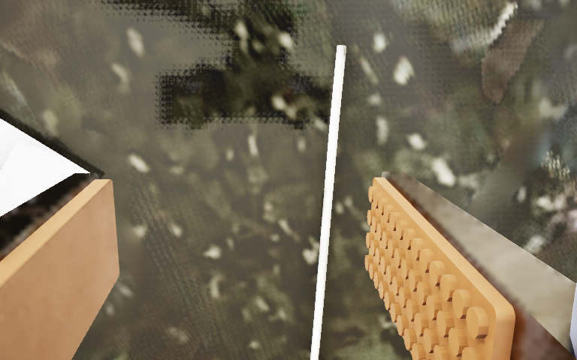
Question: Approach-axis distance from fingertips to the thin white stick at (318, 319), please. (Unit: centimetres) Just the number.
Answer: 8.9

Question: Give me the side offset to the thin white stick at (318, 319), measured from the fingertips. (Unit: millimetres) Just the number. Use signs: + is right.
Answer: 28

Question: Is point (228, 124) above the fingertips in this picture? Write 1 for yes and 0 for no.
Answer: 1

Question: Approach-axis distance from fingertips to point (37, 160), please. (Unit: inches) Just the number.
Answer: 3.3

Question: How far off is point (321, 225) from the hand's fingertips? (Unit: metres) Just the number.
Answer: 0.101

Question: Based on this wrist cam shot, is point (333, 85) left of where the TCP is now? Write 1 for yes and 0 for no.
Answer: 0

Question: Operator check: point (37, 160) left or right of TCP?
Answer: left

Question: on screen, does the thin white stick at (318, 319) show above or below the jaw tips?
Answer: below

